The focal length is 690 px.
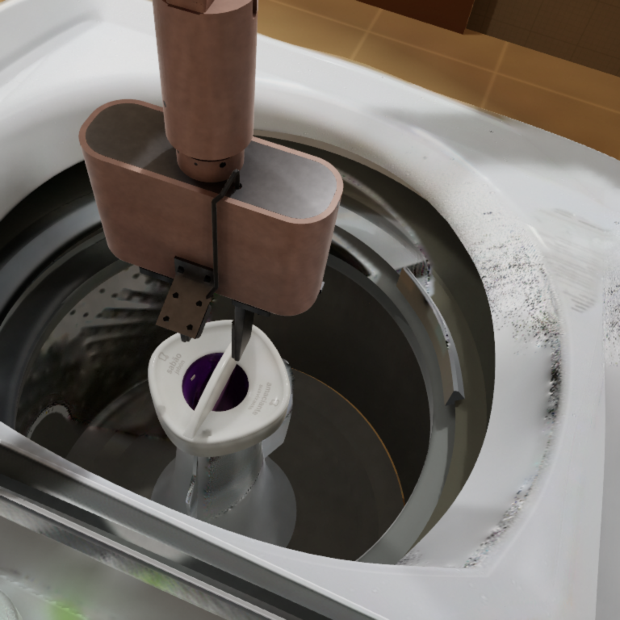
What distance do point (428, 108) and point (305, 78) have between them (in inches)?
4.92

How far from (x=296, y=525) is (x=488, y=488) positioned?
0.482 metres

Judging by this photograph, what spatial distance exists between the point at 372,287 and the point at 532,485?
317mm

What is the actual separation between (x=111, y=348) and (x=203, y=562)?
1.910 ft

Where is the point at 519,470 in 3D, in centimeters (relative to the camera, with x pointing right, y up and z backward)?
(14.1, -10.8, -46.4)

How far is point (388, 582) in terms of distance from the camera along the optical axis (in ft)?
1.273

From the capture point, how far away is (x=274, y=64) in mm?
694

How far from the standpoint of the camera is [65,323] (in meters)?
0.804

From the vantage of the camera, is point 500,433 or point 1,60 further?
point 1,60

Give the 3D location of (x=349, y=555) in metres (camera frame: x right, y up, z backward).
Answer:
(0.054, -0.329, -0.927)

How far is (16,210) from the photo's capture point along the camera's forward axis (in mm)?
649

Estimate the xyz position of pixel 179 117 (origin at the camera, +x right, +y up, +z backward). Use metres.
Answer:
(-0.064, 0.094, -0.337)

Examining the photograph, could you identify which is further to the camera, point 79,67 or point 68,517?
point 79,67

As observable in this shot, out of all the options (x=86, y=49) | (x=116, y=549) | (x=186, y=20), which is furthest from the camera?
(x=86, y=49)

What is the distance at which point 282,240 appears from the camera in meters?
0.380

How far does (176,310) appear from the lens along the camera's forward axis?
0.434m

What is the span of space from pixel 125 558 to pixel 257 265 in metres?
0.174

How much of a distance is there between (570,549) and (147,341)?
0.658 metres

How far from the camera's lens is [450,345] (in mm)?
615

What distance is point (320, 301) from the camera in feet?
2.935

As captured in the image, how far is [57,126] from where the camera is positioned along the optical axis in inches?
24.35

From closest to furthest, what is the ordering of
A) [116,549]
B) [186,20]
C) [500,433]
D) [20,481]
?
[186,20] → [116,549] → [20,481] → [500,433]

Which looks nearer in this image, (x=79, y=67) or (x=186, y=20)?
(x=186, y=20)
